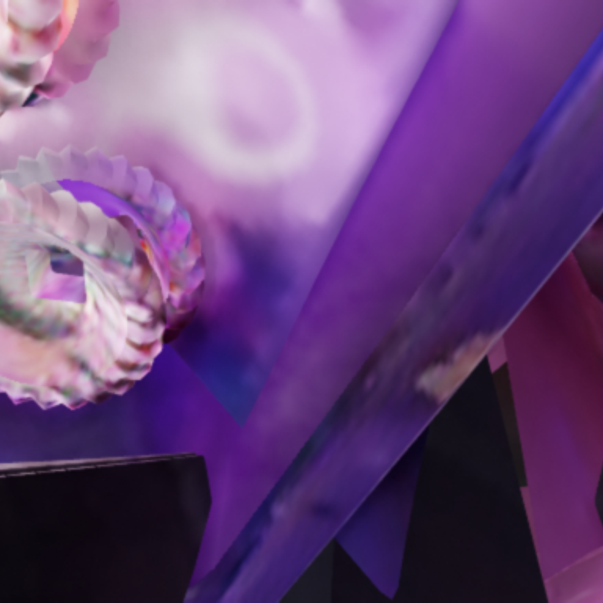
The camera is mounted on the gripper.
**Question:** the 3d offset from hand to pixel <497, 49> in hand frame
Report lengths in mm.
**Answer:** Right 18 mm / up 62 mm / forward 49 mm

**Question:** the 3d offset from hand to pixel <195, 116> in hand frame
Report lengths in mm.
**Answer:** Left 54 mm / up 36 mm / forward 98 mm

**Question:** Lateral shift needed to align the end effector with pixel <281, 396> (mm)?
**Answer:** Left 28 mm

**Question:** How far to go forward till I'm level with pixel <281, 396> (mm)?
**Answer:** 45 mm

